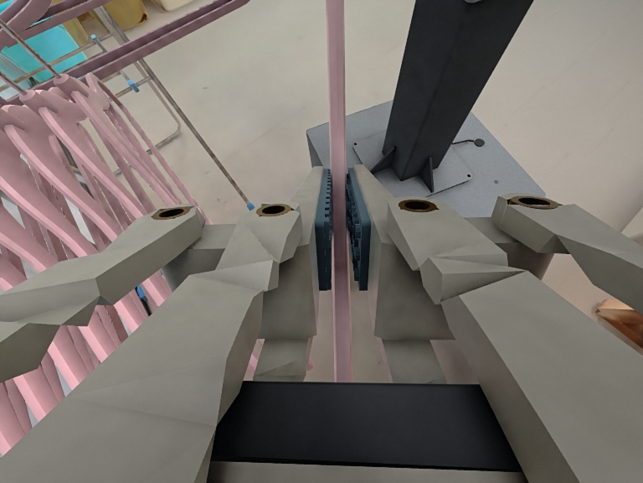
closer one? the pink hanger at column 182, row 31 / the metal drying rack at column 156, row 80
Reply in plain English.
The pink hanger at column 182, row 31 and the metal drying rack at column 156, row 80 differ in depth, and the closer of them is the pink hanger.
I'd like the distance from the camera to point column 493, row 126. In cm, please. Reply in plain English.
In this image, the depth of point column 493, row 126 is roughly 109.1 centimetres.
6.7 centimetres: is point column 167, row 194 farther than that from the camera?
yes
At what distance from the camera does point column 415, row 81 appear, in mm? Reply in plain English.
From the lens, point column 415, row 81 is about 459 millimetres away.
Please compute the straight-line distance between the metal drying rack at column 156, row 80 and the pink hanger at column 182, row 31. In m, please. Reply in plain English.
From the metal drying rack at column 156, row 80 to the pink hanger at column 182, row 31 it is 0.318 metres.
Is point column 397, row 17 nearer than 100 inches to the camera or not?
yes
